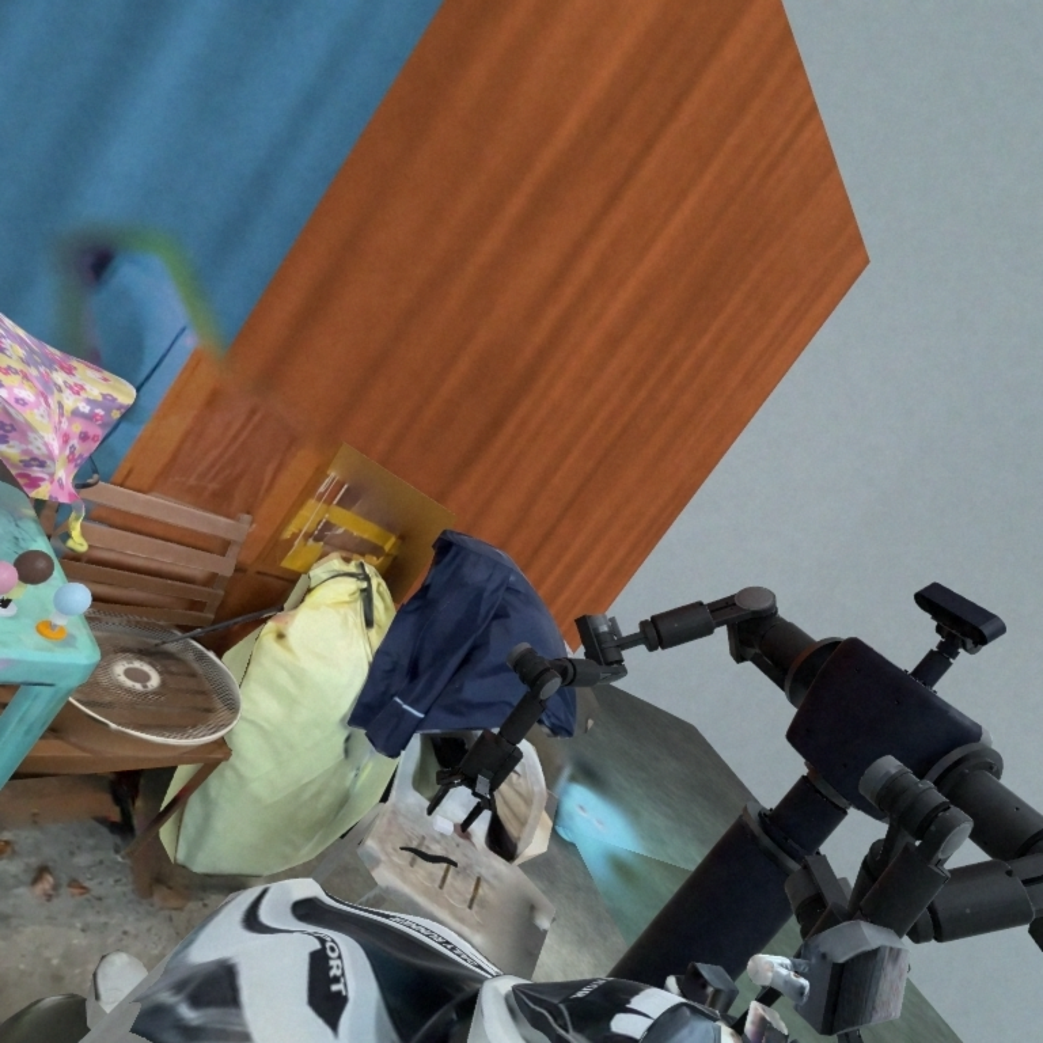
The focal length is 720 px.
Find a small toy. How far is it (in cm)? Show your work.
Location: (63, 600)
Endpoints: (42, 636), (83, 585)
Size in the image = √((83 - 42)² + (636 - 585)²) = 65 px
Physical size ≈ 8.1 cm
Distance = focal length × physical size / size in the image = 720 × 8.1 / 65 = 89.7 cm
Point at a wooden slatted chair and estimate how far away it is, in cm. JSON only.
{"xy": [143, 542], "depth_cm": 135.8}
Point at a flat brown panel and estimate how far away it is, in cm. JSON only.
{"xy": [364, 520], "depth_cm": 173.3}
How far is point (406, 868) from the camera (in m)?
1.216
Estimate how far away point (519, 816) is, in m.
1.533
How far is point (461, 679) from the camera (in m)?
1.552
